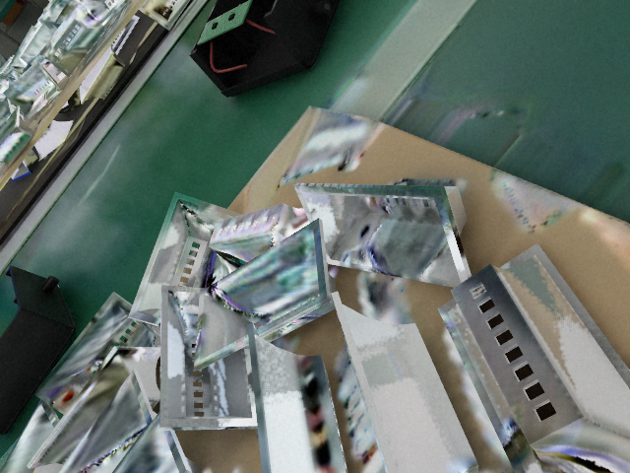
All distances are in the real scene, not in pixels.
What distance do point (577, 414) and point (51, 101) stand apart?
0.578 meters

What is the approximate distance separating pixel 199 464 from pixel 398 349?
0.102 meters

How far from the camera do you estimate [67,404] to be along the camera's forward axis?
0.852ft

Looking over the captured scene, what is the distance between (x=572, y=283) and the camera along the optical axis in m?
0.141

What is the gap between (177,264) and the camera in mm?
262

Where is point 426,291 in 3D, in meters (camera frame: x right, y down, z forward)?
(0.035, 0.017, 0.170)

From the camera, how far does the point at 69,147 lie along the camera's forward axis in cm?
56.2

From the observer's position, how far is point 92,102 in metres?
0.588

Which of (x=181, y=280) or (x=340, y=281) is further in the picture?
(x=181, y=280)

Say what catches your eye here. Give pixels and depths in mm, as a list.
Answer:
- slotted silver casing (569, 329): 129 mm

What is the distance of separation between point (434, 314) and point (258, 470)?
3.14 inches

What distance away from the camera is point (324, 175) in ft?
0.773

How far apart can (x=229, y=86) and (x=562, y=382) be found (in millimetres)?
300

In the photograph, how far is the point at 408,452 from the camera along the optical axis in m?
0.124

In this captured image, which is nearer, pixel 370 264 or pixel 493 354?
pixel 493 354

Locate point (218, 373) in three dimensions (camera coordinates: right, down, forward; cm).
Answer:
(-3.8, 5.4, 21.4)

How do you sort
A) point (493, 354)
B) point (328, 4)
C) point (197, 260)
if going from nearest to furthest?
point (493, 354)
point (197, 260)
point (328, 4)

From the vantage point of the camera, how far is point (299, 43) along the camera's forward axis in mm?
296
